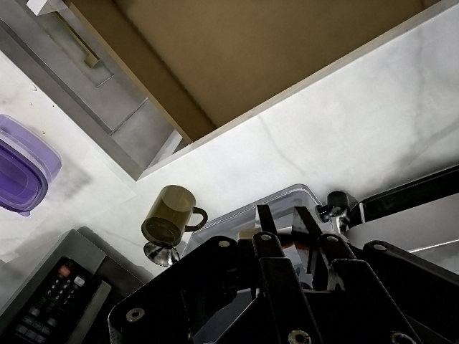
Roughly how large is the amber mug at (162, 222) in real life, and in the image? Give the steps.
Actual size ≈ 10.9 cm
Opposite edges: (144, 236), (195, 198)
Size in pixels = √((195 − 144)² + (236 − 198)²) = 64 px
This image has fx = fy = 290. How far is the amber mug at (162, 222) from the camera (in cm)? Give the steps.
Depth = focal length × actual size / size in pixels = 290 × 10.9 / 64 = 49.4 cm
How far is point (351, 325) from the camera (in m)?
0.084
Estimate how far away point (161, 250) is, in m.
0.633
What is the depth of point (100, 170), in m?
0.538
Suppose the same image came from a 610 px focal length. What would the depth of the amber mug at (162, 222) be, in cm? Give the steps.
Depth = focal length × actual size / size in pixels = 610 × 10.9 / 64 = 103.9 cm
